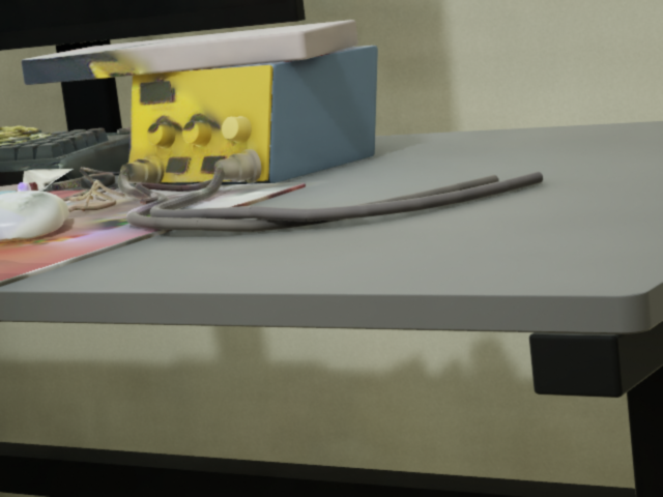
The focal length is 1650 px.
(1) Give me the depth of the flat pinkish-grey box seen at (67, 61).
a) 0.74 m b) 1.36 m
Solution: b)
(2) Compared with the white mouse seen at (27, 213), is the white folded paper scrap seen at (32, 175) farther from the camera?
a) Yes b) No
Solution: a)
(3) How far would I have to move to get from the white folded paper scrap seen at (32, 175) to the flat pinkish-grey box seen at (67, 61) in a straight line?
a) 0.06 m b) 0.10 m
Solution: b)
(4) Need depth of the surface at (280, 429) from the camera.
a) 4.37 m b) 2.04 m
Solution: b)
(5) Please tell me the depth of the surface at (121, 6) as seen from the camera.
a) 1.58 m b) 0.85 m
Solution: a)
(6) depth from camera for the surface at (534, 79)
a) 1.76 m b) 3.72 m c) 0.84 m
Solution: a)
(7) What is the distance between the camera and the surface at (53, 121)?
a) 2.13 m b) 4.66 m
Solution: a)
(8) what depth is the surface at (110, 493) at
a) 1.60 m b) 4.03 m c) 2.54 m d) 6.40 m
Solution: a)
